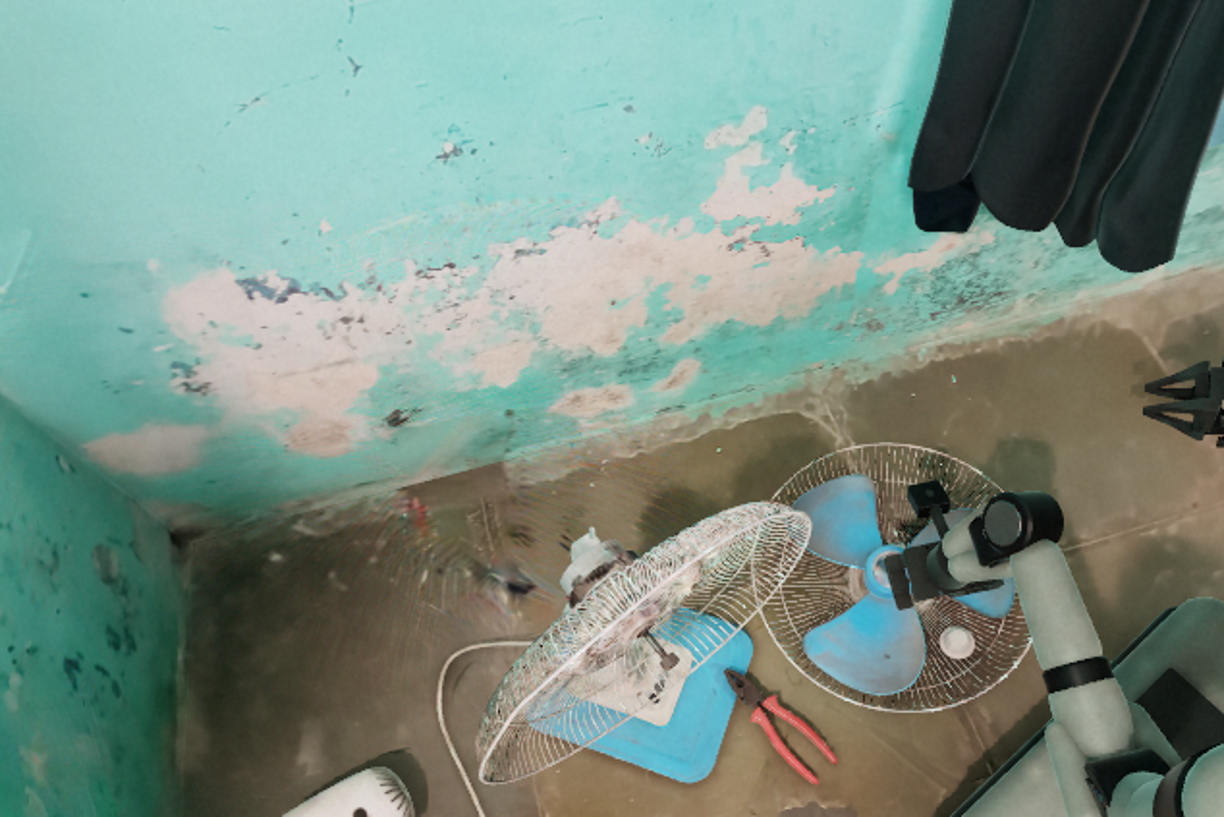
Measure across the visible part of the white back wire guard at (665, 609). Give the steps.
Physical size ≈ 40.0 cm
Edges: (478, 760), (793, 508)
Size in the image = √((793 − 478)² + (760 − 508)²) = 403 px
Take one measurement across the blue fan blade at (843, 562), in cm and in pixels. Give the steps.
Physical size ≈ 33.4 cm
Edges: (824, 483), (876, 695)
Size in the image = √((876 − 824)² + (695 − 483)²) = 218 px
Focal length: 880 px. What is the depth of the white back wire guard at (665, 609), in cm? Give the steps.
Distance from the camera = focal length × physical size / size in the image = 880 × 40.0 / 403 = 87.3 cm
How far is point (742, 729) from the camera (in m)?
1.196
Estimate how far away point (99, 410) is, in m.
1.072
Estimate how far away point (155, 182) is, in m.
0.852
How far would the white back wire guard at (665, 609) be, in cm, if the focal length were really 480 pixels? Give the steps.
Distance from the camera = focal length × physical size / size in the image = 480 × 40.0 / 403 = 47.6 cm
